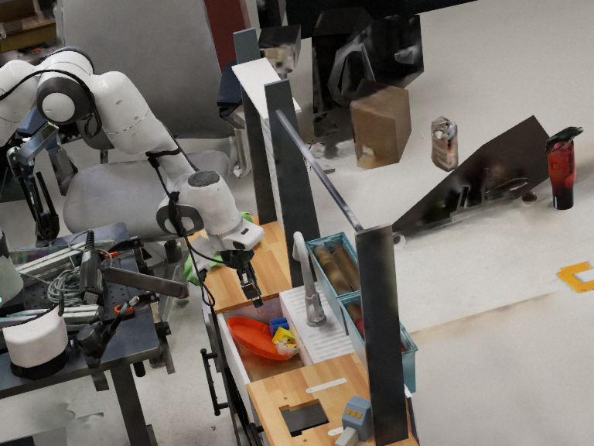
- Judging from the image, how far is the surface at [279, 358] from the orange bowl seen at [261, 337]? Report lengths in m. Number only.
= 0.12
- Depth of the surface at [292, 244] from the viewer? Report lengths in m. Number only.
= 3.58
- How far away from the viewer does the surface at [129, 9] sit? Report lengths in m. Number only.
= 4.44
